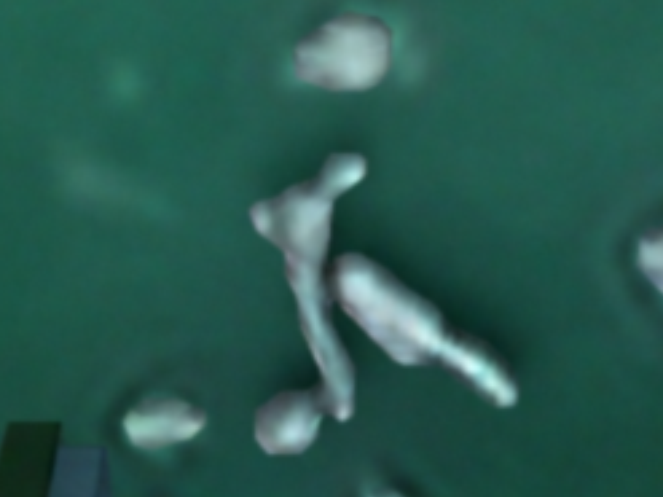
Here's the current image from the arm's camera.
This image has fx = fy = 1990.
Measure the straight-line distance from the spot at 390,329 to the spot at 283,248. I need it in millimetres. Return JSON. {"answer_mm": 11}
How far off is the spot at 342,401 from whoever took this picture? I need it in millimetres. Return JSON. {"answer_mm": 158}
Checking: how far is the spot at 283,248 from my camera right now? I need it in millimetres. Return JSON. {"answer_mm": 149}
